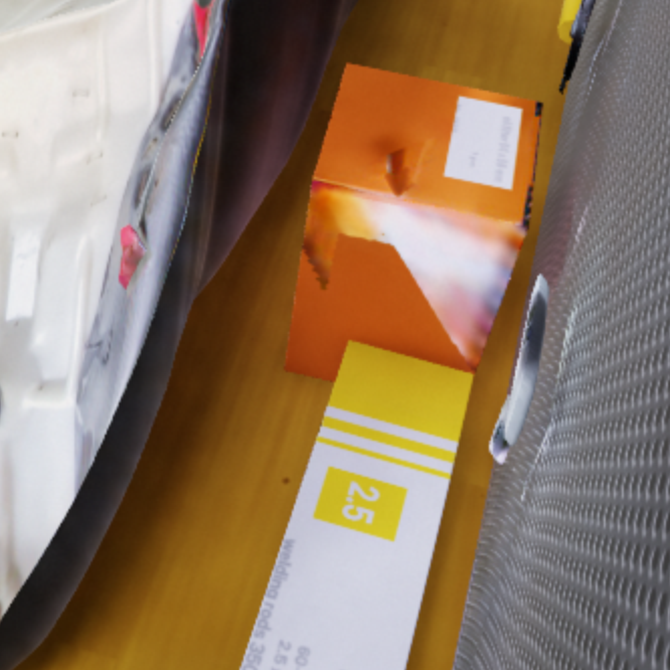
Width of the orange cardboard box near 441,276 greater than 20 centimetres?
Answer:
nope
